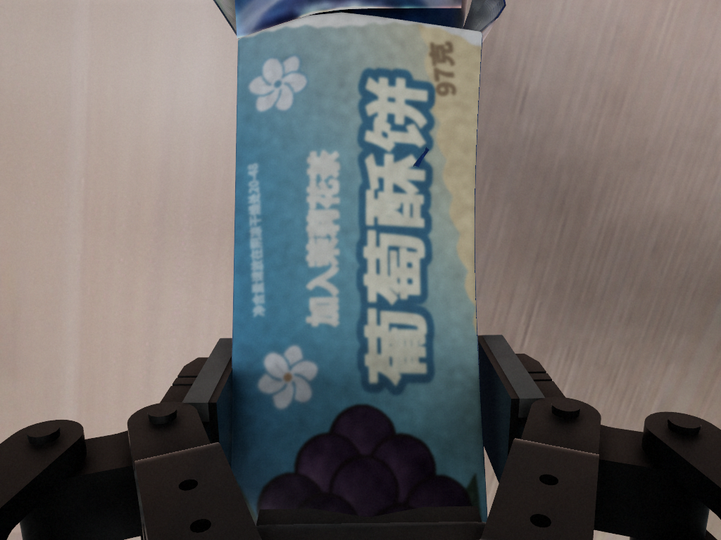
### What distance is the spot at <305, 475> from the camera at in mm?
roughly 127 millimeters

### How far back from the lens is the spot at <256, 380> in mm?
roughly 131 millimeters

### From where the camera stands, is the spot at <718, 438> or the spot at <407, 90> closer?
the spot at <718, 438>

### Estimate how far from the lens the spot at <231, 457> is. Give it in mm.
roughly 129 millimeters

